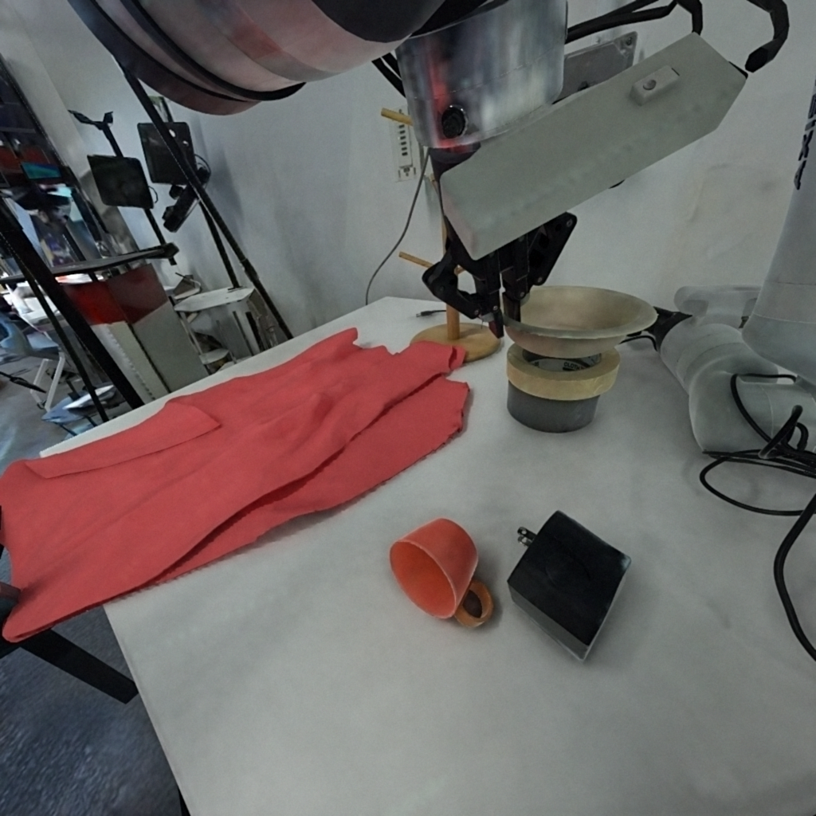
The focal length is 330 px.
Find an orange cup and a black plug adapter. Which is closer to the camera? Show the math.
Orange cup: at (434, 570), depth ≈ 25.7 cm
Black plug adapter: at (551, 593), depth ≈ 19.0 cm
Comparison: 19.0 < 25.7
Closer: black plug adapter
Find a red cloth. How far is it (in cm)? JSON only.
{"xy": [217, 437], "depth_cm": 43.6}
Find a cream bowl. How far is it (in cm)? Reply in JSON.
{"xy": [557, 321], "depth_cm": 40.4}
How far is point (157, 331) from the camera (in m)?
1.061
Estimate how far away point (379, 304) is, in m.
0.883
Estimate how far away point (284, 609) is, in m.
0.248
